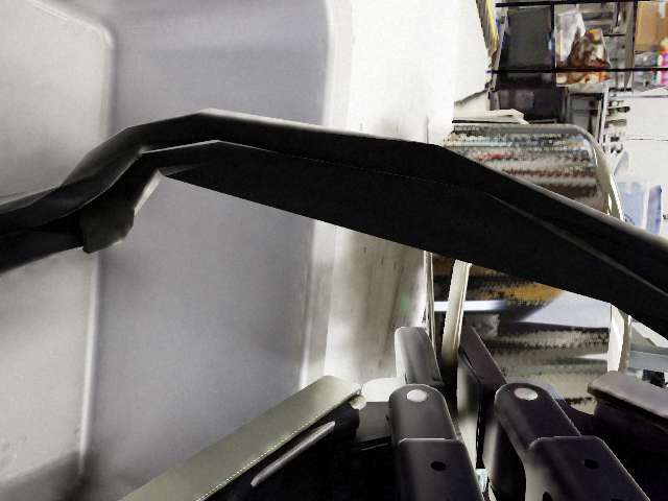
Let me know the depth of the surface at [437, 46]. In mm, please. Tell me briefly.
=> The camera is separated from the surface at [437, 46] by 277mm.
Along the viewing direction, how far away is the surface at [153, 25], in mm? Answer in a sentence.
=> Relative to the camera, the surface at [153, 25] sits at a depth of 168mm.
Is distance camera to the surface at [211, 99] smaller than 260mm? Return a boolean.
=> True
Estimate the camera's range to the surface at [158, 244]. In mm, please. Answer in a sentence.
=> The distance from the camera to the surface at [158, 244] is 173mm.
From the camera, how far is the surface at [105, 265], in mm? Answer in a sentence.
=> The distance from the camera to the surface at [105, 265] comes out to 178mm.
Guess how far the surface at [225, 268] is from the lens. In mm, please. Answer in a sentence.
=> The picture puts the surface at [225, 268] at a depth of 169mm.
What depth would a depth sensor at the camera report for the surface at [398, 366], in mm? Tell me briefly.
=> The depth of the surface at [398, 366] is 161mm.
